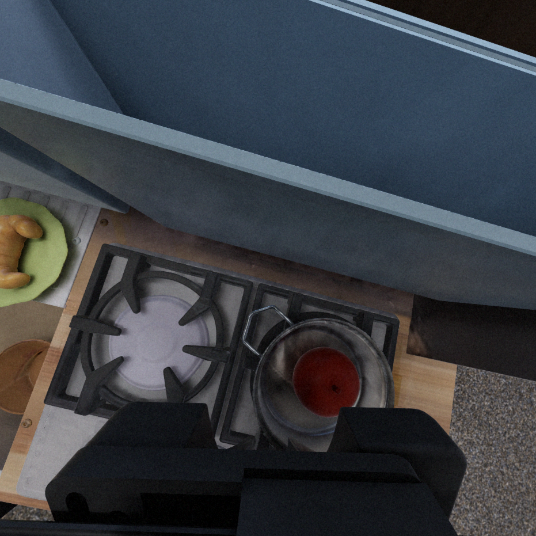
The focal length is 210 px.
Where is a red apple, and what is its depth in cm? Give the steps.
Position in the image: (320, 388)
Endpoints: (298, 399), (353, 363)
Size in pixels = sqrt((353 - 298)^2 + (399 - 363)^2) = 66 px
Physical size: about 4.5 cm
Distance from the camera = focal length * physical size / size in pixels = 210 * 4.5 / 66 = 14.3 cm
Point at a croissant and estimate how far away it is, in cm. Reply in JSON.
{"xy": [0, 267], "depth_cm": 17.8}
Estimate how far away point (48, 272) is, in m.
0.192
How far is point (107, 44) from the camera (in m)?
0.074
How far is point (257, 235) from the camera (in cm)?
11.2
